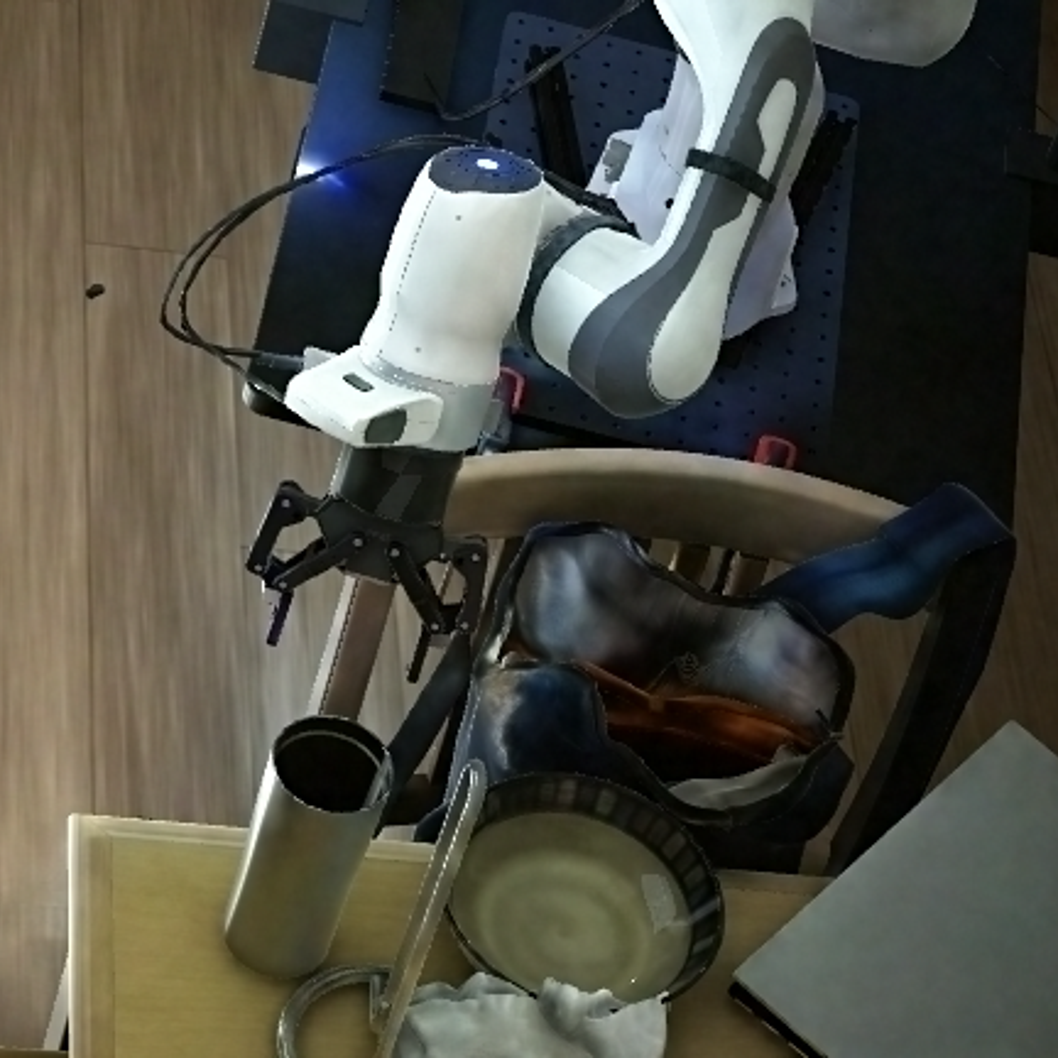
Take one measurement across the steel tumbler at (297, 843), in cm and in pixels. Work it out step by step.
Actual size ≈ 7.5 cm
Endpoints: (250, 828), (359, 864)
Size in the image = √((359 − 250)² + (864 − 828)²) = 115 px
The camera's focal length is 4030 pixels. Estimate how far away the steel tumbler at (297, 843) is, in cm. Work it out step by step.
Distance from the camera = focal length × actual size / size in the image = 4030 × 7.5 / 115 = 262.8 cm
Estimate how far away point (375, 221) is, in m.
3.176
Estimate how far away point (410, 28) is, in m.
3.320
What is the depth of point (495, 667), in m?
2.874
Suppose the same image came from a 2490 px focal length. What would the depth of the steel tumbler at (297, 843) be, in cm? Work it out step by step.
Distance from the camera = focal length × actual size / size in the image = 2490 × 7.5 / 115 = 162.4 cm
